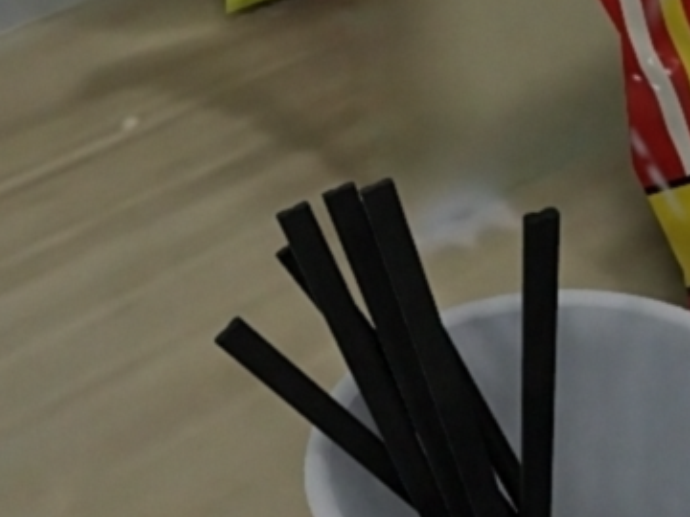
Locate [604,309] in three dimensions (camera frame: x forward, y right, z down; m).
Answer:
(0.188, 0.043, 0.008)

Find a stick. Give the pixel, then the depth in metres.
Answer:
(399, 251), 0.149 metres

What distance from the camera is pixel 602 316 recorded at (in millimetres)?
189

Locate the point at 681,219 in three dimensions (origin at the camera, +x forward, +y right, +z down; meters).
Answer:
(0.266, 0.080, -0.009)

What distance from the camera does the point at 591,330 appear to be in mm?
191

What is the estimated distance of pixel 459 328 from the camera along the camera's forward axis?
0.19 meters

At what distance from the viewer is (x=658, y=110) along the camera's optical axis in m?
0.26

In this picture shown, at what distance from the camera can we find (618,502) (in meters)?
0.21

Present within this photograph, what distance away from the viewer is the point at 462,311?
0.630 feet

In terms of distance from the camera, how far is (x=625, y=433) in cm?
19.8

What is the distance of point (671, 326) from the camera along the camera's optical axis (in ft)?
0.60
